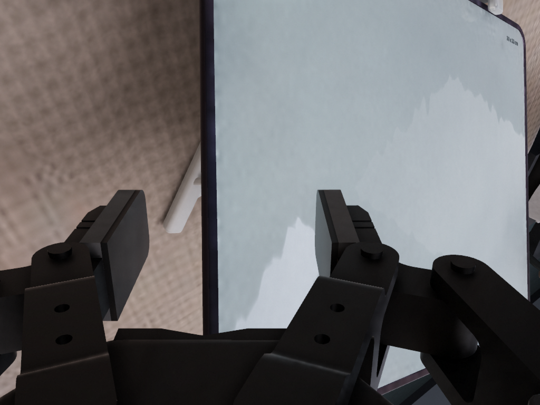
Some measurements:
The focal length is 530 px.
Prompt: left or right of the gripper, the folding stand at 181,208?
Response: left

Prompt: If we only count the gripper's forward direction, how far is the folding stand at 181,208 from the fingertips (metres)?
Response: 0.157

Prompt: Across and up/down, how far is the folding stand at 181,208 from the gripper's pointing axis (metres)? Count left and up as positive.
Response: (0.043, -0.064)

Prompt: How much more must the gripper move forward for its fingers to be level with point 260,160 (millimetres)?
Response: 50

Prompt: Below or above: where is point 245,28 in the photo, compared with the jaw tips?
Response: Above

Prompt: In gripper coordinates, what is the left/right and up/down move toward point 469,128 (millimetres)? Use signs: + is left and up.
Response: (-136, -19)

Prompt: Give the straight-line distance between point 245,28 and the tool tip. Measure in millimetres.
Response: 83

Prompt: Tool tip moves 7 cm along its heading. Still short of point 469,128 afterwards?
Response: Yep

